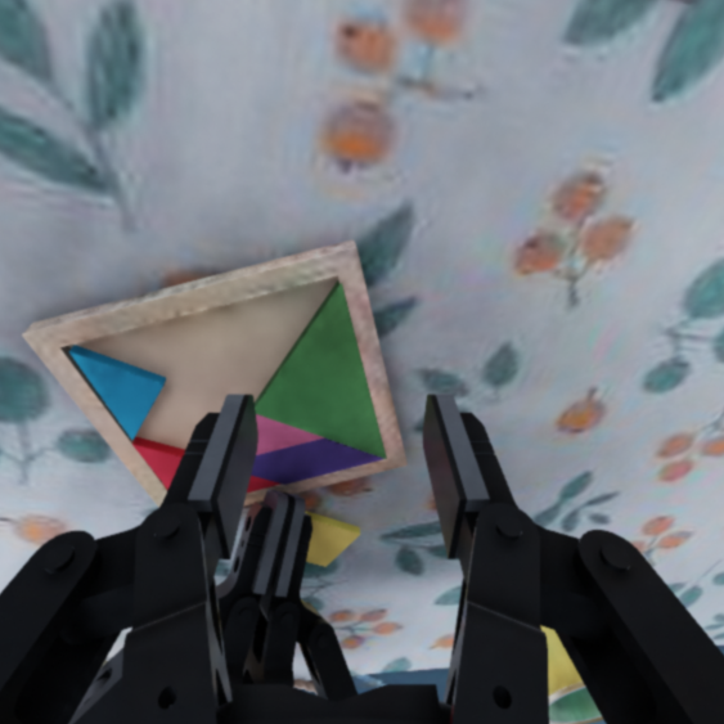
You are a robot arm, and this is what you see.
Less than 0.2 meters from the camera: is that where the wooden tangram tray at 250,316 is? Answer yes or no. yes
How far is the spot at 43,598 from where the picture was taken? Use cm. 8.0 centimeters
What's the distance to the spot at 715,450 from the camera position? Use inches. 10.3 inches
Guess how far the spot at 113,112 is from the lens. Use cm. 11.0 centimeters
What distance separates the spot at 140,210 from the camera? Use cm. 12.9 centimeters
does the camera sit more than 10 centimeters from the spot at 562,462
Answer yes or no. yes
